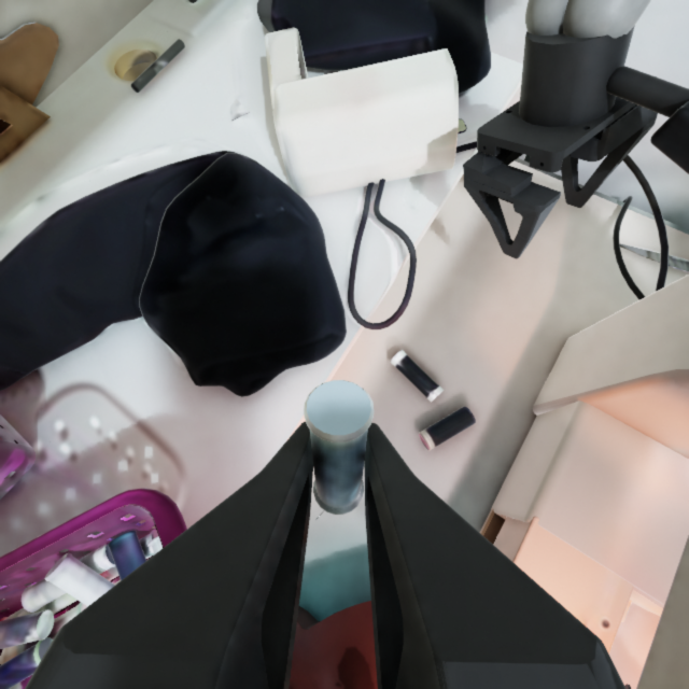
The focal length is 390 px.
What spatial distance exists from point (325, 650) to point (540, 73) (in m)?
0.409

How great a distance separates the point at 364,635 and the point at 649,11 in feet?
1.852

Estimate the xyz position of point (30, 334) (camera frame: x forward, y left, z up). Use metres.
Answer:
(0.316, 0.255, 0.008)

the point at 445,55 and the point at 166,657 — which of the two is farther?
the point at 445,55

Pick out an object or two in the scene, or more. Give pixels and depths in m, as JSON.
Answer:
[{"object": "black cord", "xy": [379, 192], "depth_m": 0.371}, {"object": "black garment", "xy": [222, 258], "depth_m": 0.308}, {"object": "cream box", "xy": [380, 118], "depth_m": 0.336}, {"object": "black thread spool", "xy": [399, 362], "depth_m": 0.392}, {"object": "light grey spool", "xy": [71, 570], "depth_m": 0.233}]

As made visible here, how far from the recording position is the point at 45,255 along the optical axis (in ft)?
1.053

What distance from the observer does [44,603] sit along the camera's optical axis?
0.247 m

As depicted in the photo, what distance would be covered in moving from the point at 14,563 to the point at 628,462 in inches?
16.04

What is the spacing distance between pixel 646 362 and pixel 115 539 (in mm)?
364

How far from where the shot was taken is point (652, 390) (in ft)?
0.801

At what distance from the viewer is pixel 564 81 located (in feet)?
0.749

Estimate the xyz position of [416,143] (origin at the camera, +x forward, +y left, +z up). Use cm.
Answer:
(35.1, -6.5, 18.1)

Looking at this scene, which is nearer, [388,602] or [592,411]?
[388,602]

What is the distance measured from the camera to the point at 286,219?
33.5cm

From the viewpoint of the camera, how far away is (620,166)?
1.514 feet

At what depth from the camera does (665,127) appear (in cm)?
20.7

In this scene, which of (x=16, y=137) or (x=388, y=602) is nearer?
(x=388, y=602)

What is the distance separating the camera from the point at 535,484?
0.302 metres
